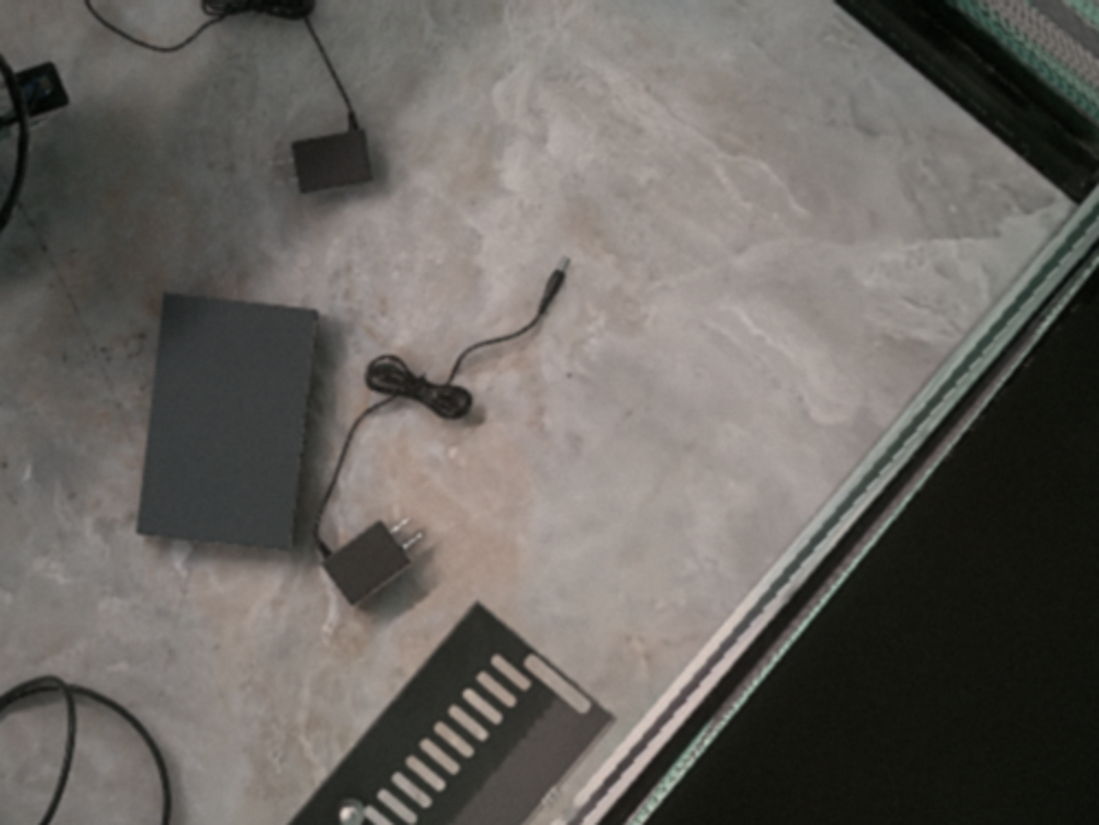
Question: Is the dark grey box seen at (213, 389) small enough across to fit a 0.5 ft opening?
Answer: yes

Question: Could you estimate how far the black ethernet cable seen at (47, 683) is from the camera, in feet? A rough figure will do. Use a full sentence.
Answer: The black ethernet cable seen at (47, 683) sits 14 ft from the camera.

